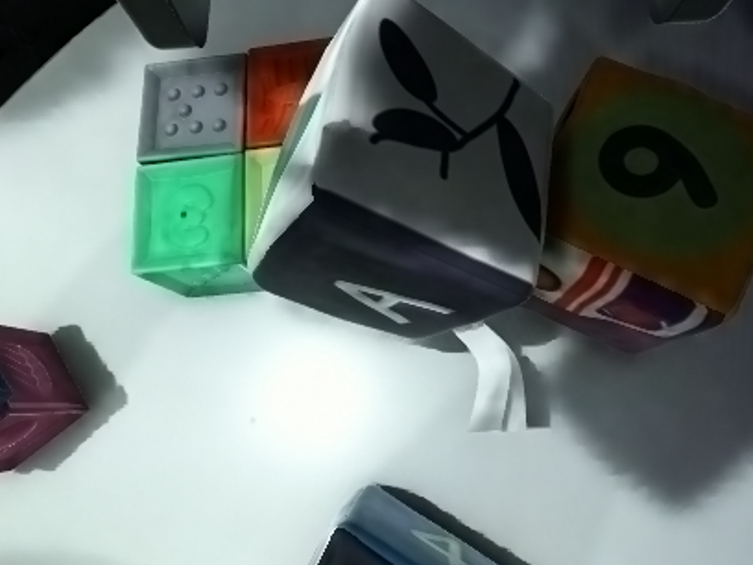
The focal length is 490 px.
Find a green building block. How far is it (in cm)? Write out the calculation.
Location: (194, 216)
Opposite edges: (133, 236), (245, 222)
Size in pixels = √((245 - 133)² + (236 - 222)²) = 113 px
Actual size ≈ 5.3 cm
Distance from the camera = focal length × actual size / size in pixels = 490 × 5.3 / 113 = 23.0 cm
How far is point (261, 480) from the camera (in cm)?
24.6
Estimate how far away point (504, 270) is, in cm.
14.2
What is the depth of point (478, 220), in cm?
13.8
